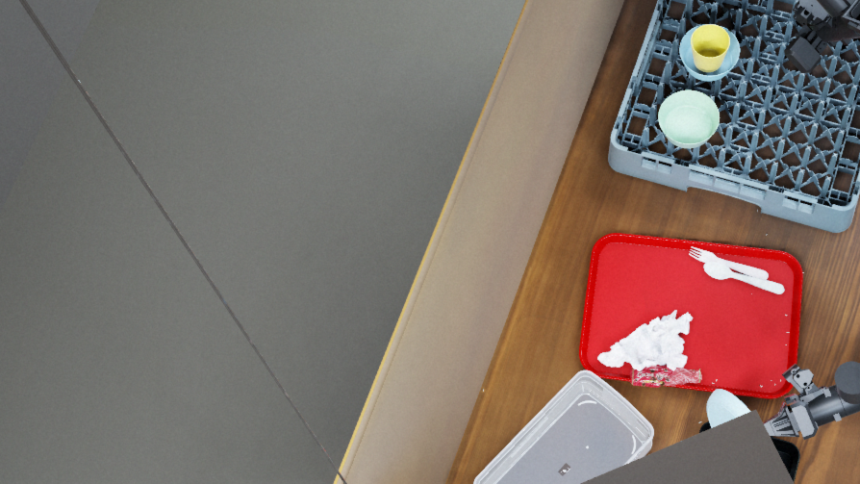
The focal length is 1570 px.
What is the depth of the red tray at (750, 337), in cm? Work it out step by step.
Actual size ≈ 41.4 cm
Edges: (585, 302), (799, 327)
Apparent size = √((799 − 585)² + (327 − 302)²) = 215 px
Distance = focal length × actual size ÷ apparent size = 1570 × 41.4 ÷ 215 = 302.3 cm
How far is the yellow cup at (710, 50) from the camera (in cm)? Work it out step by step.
Actual size ≈ 9.8 cm
Edges: (710, 24), (710, 71)
Apparent size = 71 − 24 = 47 px
Distance = focal length × actual size ÷ apparent size = 1570 × 9.8 ÷ 47 = 327.4 cm
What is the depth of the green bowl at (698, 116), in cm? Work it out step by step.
Actual size ≈ 11.6 cm
Edges: (667, 97), (708, 138)
Apparent size = √((708 − 667)² + (138 − 97)²) = 58 px
Distance = focal length × actual size ÷ apparent size = 1570 × 11.6 ÷ 58 = 314.0 cm
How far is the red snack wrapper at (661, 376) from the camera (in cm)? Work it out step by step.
Actual size ≈ 13.7 cm
Edges: (630, 376), (702, 376)
Apparent size = 702 − 630 = 72 px
Distance = focal length × actual size ÷ apparent size = 1570 × 13.7 ÷ 72 = 298.7 cm
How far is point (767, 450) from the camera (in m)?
1.122
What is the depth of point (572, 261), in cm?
316.0
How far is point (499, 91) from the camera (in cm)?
249.2
